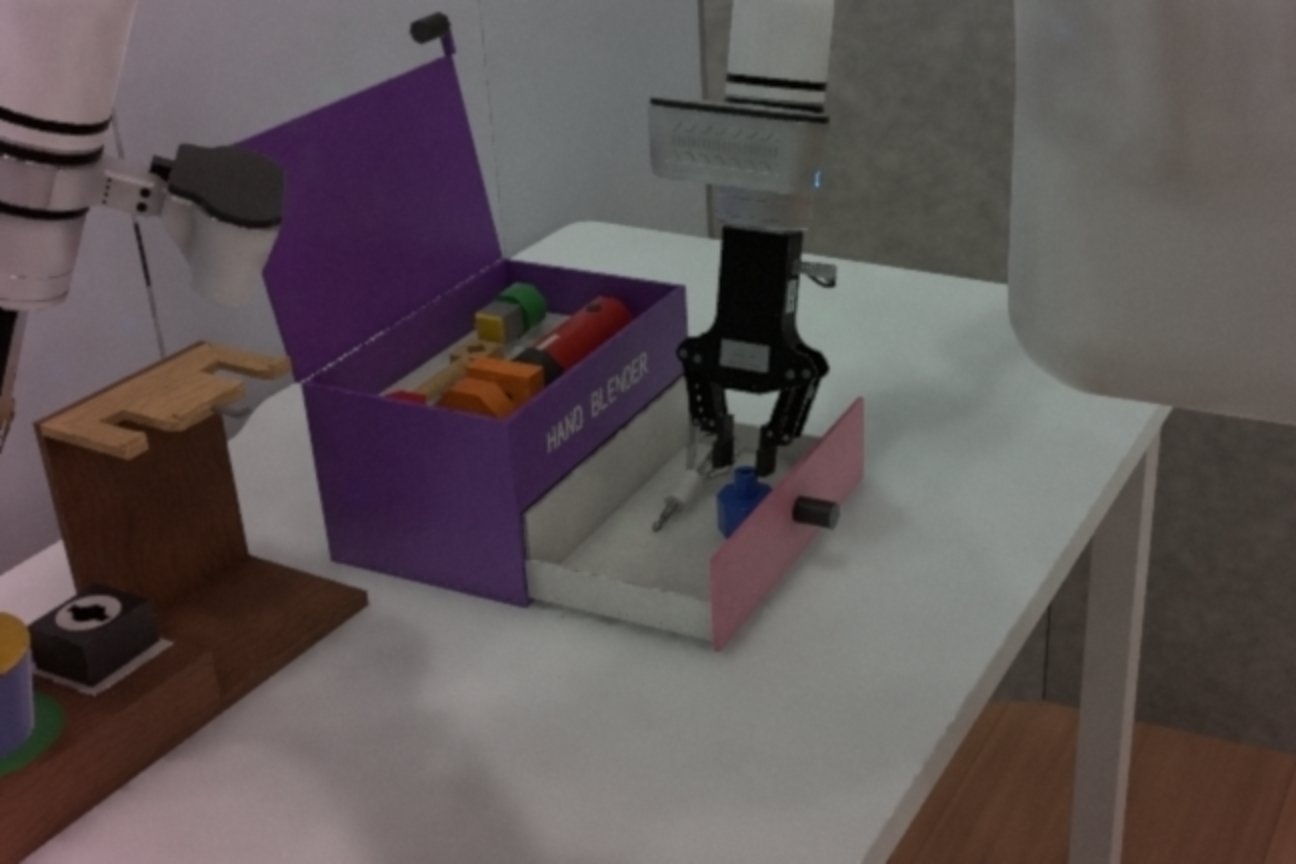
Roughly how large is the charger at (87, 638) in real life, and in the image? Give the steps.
Real size ≈ 6.3 cm
Edge pixels: (38, 669), (149, 600)
Size in the image = √((149 - 38)² + (669 - 600)²) = 131 px
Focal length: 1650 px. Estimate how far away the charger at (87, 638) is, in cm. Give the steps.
Distance = focal length × real size / size in the image = 1650 × 6.3 / 131 = 79.4 cm
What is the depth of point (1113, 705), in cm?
143.5
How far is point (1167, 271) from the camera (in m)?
0.613
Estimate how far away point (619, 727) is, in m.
0.851
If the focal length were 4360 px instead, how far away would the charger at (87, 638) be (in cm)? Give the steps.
Distance = focal length × real size / size in the image = 4360 × 6.3 / 131 = 209.7 cm
